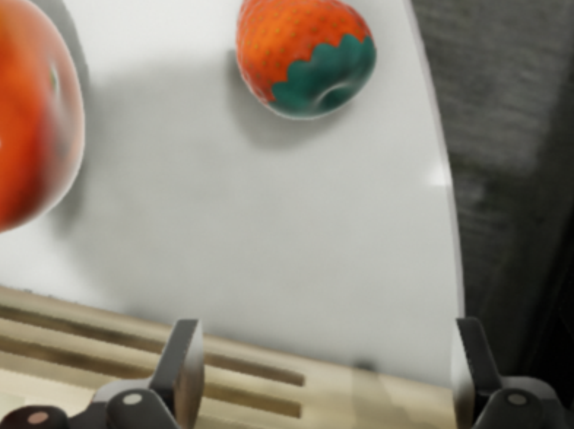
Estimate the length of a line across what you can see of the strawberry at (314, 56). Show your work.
Physical size ≈ 4.5 cm
Edges: (235, 37), (373, 71)
Apparent size = √((373 - 235)² + (71 - 37)²) = 142 px
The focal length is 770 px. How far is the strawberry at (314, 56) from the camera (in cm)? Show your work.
Distance from the camera = focal length × physical size / apparent size = 770 × 4.5 / 142 = 24.4 cm
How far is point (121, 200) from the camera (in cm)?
28.6
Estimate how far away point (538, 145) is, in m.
1.037
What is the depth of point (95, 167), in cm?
28.2
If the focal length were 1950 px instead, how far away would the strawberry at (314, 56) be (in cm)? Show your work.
Distance from the camera = focal length × physical size / apparent size = 1950 × 4.5 / 142 = 61.8 cm
